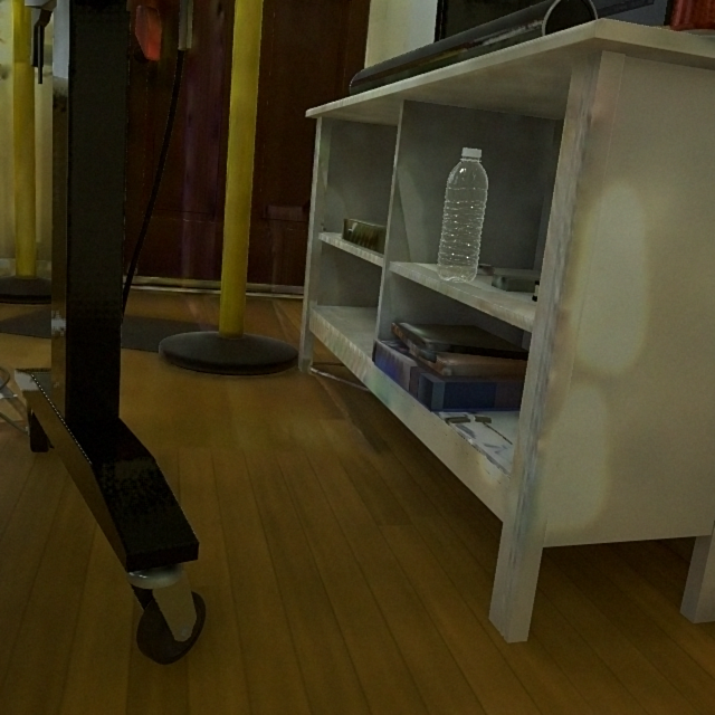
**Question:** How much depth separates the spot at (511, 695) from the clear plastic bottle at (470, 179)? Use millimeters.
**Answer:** 293 mm.

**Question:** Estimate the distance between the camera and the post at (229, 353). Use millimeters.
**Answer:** 1820 mm.

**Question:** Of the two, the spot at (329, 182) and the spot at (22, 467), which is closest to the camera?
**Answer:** The spot at (22, 467).

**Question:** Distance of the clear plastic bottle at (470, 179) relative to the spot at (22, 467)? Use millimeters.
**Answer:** 826 mm.

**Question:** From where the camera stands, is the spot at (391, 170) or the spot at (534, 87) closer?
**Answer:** The spot at (534, 87).

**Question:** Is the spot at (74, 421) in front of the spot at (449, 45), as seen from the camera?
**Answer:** Yep.

